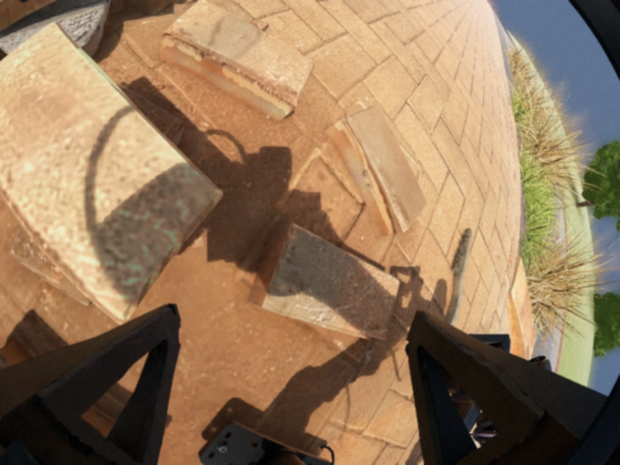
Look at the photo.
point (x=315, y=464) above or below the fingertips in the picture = below
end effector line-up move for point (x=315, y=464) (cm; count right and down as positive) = +1.4, +34.4
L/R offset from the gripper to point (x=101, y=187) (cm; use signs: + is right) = -10.2
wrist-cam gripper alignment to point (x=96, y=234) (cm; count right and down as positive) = -10.2, -2.4
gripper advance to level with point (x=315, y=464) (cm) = 3.5
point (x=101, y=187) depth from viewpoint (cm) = 10.8
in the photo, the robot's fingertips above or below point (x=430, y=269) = below
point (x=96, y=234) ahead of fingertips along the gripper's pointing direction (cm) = 2.7
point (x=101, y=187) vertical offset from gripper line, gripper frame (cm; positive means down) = -4.5
